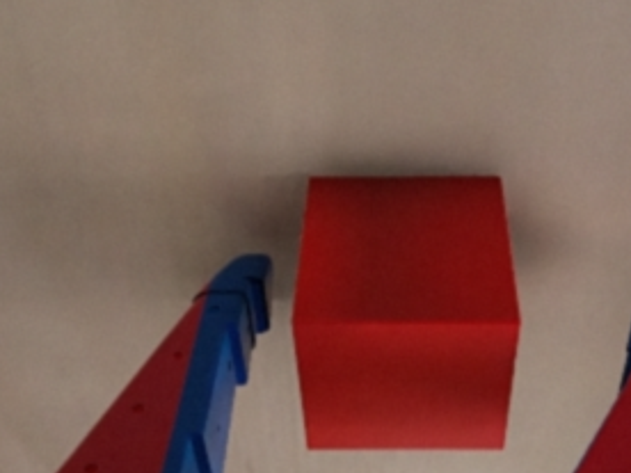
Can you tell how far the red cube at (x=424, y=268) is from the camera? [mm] 122
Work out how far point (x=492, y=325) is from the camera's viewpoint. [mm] 115
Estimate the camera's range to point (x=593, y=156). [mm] 133
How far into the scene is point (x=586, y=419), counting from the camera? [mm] 179
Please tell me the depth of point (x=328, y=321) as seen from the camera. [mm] 117
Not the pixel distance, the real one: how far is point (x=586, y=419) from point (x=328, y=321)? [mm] 87
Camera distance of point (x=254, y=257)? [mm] 142
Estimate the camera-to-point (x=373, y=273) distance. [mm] 122
